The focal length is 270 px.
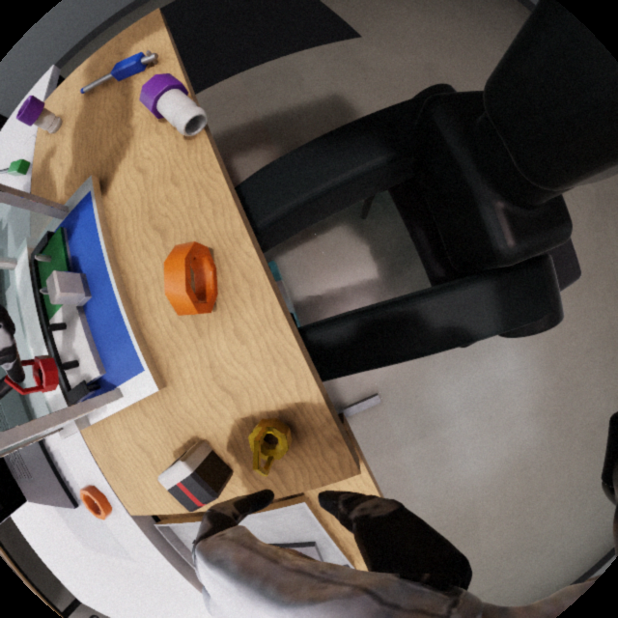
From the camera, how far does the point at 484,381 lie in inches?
33.51

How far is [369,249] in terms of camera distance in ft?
2.904

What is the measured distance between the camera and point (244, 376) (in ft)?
0.556

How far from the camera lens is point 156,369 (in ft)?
0.566

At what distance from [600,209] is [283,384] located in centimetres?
173.4

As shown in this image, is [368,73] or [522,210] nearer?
[522,210]

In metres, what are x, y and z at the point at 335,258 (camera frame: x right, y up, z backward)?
(0.089, 0.169, -0.896)

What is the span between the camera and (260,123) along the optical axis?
0.913 metres

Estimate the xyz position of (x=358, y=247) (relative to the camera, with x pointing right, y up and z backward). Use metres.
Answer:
(0.167, 0.206, -0.888)

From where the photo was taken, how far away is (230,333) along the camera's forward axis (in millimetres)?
170

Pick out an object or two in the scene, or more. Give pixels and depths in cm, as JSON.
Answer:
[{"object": "pegboard", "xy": [68, 295], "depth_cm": 14.3}, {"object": "collar", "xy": [181, 291], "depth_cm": 13.0}, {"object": "hollow tube", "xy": [159, 98], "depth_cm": 14.5}, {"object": "yellow ring", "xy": [259, 442], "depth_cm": 13.6}, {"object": "red ring", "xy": [46, 380], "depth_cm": 12.2}]

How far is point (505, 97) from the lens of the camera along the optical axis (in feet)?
0.422

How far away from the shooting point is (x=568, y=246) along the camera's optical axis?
15.72 inches

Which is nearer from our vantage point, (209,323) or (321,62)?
(209,323)

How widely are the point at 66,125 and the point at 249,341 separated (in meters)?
0.374

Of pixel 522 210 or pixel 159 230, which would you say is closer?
pixel 159 230

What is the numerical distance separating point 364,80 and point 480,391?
4.446ft

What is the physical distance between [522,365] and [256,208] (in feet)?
3.604
